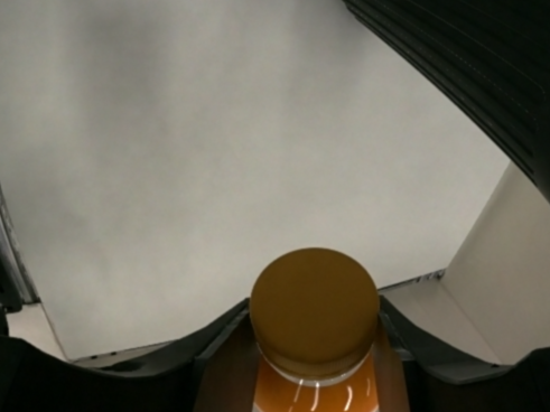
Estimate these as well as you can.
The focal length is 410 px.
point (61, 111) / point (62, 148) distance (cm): 3.5
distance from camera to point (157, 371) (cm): 7.1
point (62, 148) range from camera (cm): 31.8
